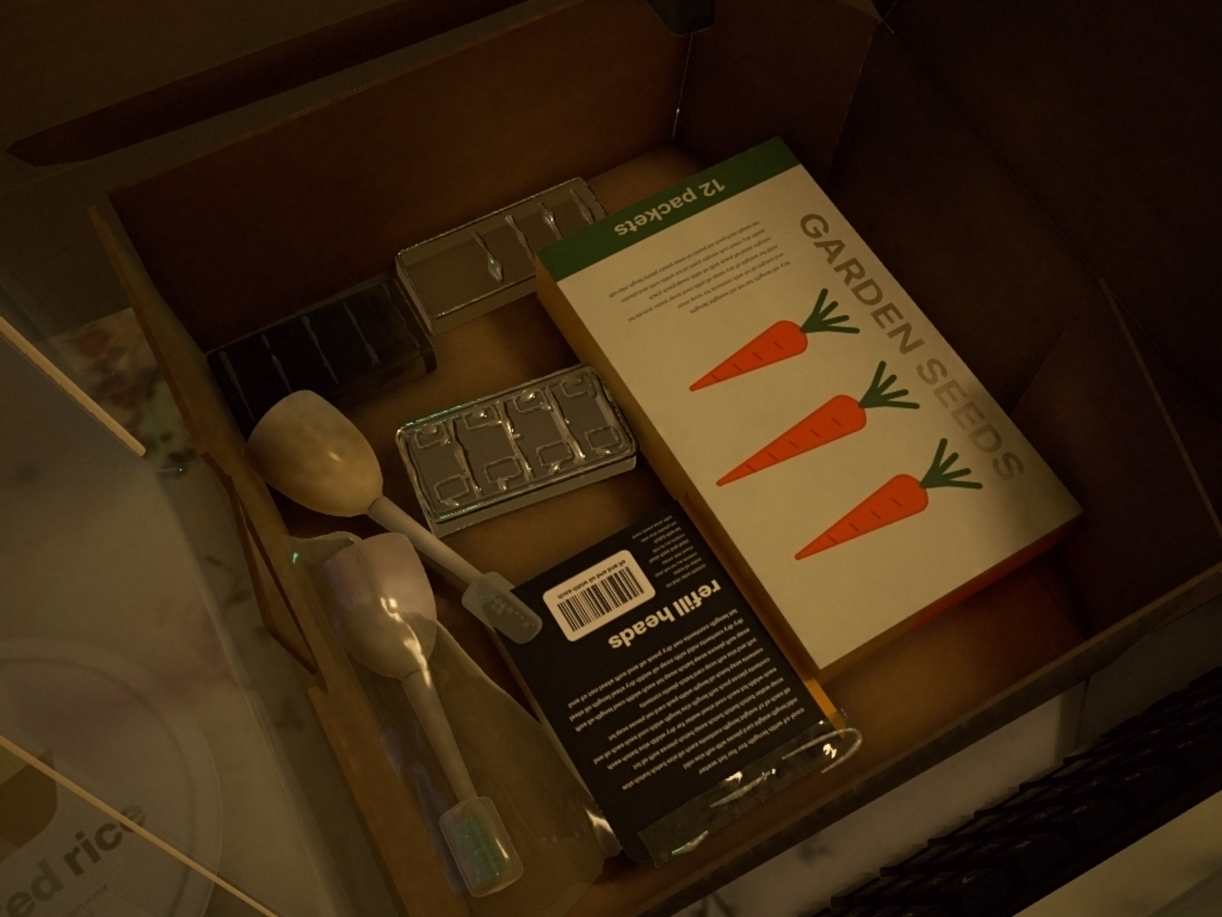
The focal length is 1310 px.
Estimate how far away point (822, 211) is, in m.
0.50
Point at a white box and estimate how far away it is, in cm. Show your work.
Position in the image: (901, 436)
Edges: (640, 200), (956, 604)
Span in pixels = √((956 − 640)² + (604 − 200)²) = 513 px
Real span ≈ 19.1 cm
Distance = focal length × real span / span in pixels = 1310 × 19.1 / 513 = 48.8 cm
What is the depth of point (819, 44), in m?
0.48
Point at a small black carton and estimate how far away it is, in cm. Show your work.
Position in the image: (630, 714)
Edges: (588, 548), (750, 808)
Span in pixels = √((750 − 588)² + (808 − 548)²) = 306 px
Real span ≈ 10.2 cm
Distance = focal length × real span / span in pixels = 1310 × 10.2 / 306 = 43.7 cm
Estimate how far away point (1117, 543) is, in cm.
43.1
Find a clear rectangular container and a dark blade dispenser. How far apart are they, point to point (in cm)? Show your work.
Clear rectangular container: pixel (485, 265), depth ≈ 52.0 cm
Dark blade dispenser: pixel (310, 349), depth ≈ 49.5 cm
Offset across the image ≈ 7.3 cm
Depth offset = 52.0 − 49.5 = 2.5 cm
Total distance = √(offset across the image² + depth offset²) = √(7.3² + 2.5²) = 7.7 cm
